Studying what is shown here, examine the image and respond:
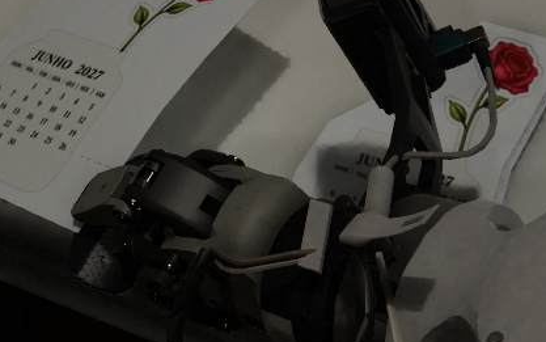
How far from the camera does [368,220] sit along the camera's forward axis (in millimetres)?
507

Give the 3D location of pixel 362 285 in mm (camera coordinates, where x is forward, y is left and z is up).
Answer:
(502, -27, -34)

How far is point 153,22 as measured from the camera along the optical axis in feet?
2.35

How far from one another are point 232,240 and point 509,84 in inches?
9.30

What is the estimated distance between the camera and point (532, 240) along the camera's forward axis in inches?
19.70

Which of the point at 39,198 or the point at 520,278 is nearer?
the point at 520,278

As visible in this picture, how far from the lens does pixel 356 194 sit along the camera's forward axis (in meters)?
0.74

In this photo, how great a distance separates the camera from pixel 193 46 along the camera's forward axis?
2.284 ft

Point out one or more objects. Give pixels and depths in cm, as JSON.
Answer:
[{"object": "red rose june calendar", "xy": [77, 47], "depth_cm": 72.6}]

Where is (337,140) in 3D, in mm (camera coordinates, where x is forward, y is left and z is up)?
(751, -29, 14)

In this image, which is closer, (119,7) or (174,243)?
(174,243)

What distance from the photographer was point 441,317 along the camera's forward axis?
51.3 cm

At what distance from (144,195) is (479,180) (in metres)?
0.20

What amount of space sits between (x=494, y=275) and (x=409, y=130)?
0.290 ft

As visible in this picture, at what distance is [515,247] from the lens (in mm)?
503

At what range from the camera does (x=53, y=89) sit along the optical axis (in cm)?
71.5

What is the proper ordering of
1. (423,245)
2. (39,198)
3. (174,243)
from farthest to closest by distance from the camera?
(39,198)
(174,243)
(423,245)

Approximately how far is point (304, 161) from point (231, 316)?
5.32 inches
